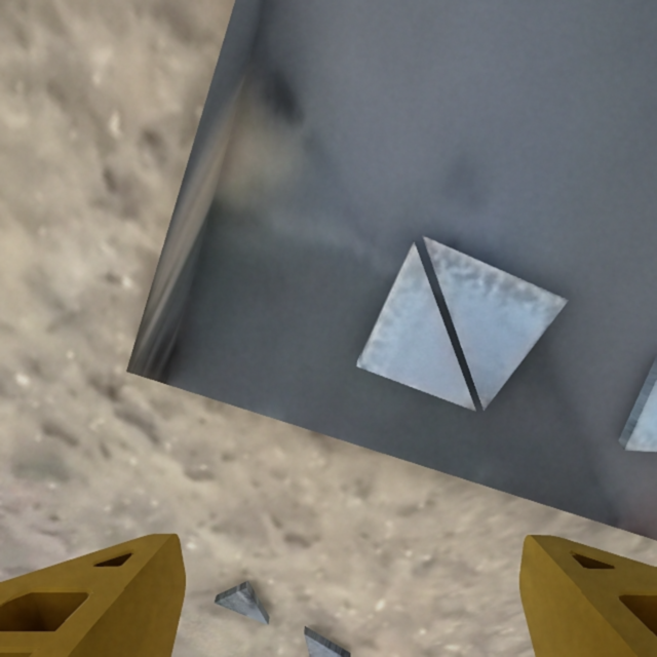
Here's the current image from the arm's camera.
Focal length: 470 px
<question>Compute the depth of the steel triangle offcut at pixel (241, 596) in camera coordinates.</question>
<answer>0.168 m from the camera.</answer>
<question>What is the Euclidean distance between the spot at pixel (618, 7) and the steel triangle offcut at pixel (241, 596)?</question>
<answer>Straight line: 0.194 m.</answer>
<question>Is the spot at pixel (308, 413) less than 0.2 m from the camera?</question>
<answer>Yes</answer>
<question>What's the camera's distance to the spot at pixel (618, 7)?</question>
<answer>It's 0.083 m away.</answer>
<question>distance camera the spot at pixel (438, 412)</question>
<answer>Maybe 0.118 m.</answer>
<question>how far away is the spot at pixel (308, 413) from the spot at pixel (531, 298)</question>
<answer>About 0.060 m.</answer>
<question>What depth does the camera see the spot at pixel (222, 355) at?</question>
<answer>Estimated at 0.115 m.</answer>
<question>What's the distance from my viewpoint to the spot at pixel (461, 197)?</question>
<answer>I'd estimate 0.097 m.</answer>
